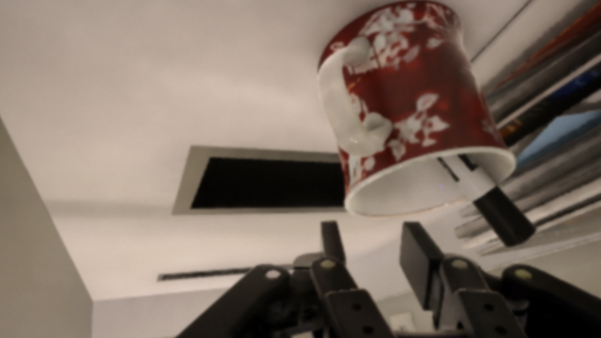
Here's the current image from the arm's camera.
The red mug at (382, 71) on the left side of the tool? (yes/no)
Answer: no
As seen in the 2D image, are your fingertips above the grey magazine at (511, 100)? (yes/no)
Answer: no
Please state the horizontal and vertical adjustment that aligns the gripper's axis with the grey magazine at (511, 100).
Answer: 120 mm to the right, 51 mm up
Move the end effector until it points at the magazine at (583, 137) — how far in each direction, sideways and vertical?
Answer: 144 mm to the right, 33 mm up
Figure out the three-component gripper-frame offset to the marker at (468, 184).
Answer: 65 mm to the right, 12 mm up, 48 mm forward
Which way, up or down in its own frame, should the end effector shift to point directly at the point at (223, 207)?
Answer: down
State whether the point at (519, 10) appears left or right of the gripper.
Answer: right
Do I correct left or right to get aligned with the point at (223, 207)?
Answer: left
